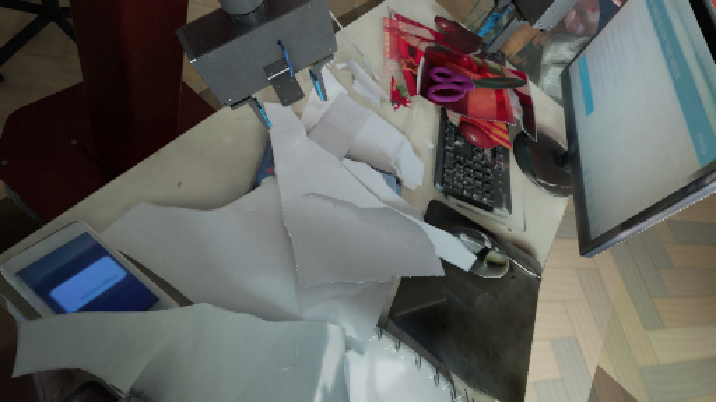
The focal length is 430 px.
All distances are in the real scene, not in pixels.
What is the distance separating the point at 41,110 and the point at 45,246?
81.9cm

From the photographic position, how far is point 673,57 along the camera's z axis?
627 mm

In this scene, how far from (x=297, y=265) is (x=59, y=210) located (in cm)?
74.6

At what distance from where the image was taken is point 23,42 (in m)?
1.356

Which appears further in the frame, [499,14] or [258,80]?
[499,14]

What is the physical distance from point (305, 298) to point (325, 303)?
24 millimetres

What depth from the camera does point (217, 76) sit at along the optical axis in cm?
43.0

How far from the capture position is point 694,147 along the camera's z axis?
1.790ft

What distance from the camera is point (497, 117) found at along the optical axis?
822 mm

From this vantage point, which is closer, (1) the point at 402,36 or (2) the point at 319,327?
(2) the point at 319,327

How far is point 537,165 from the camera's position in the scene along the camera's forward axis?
82.2 centimetres

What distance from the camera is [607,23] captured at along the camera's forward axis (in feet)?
2.693

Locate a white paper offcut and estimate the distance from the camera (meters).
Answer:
(306, 164), 0.606 meters

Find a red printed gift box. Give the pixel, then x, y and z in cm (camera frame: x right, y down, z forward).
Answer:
(488,108), at (25.3, -18.0, 82.6)

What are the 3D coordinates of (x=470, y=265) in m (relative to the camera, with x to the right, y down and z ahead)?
(0.160, 0.093, 0.609)

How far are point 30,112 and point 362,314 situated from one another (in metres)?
1.012

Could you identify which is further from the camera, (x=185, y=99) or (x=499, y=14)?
(x=185, y=99)

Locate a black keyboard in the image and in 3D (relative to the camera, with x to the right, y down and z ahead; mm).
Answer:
(491, 189), at (231, -21, 739)

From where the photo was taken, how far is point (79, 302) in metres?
0.392

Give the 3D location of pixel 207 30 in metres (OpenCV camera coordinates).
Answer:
(-0.144, -0.164, 0.408)
